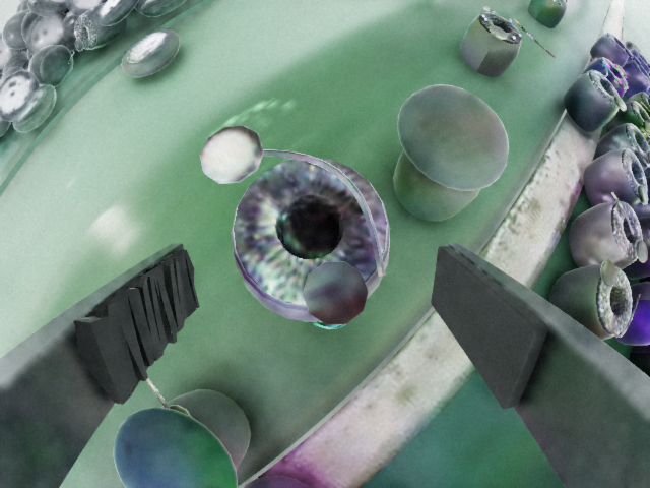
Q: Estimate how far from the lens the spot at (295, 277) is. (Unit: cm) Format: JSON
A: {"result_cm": 7.6}
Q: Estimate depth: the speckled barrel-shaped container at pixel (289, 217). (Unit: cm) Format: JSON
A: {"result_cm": 8.9}
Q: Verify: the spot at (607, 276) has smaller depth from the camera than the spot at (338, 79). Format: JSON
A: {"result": true}
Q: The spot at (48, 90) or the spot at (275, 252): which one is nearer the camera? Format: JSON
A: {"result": "spot at (275, 252)"}
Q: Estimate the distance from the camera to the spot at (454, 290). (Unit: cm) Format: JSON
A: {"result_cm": 7.2}
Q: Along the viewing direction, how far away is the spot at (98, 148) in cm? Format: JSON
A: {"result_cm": 19.5}
